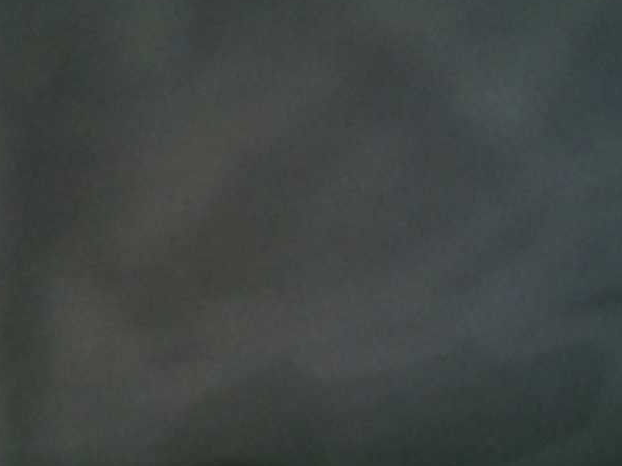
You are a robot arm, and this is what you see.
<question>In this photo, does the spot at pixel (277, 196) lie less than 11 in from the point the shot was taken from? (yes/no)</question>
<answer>Yes</answer>
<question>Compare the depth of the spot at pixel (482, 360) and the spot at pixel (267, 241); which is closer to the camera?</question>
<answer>The spot at pixel (267, 241)</answer>
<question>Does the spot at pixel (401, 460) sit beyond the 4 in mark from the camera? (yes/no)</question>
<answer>Yes</answer>
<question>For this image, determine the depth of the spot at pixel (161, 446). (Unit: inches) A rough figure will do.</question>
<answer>~5 in</answer>
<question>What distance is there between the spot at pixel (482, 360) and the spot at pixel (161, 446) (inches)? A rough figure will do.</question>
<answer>~3 in</answer>
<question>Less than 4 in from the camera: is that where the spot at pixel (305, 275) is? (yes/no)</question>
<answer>No</answer>
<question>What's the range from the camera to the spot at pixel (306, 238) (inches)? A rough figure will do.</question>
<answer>~5 in</answer>
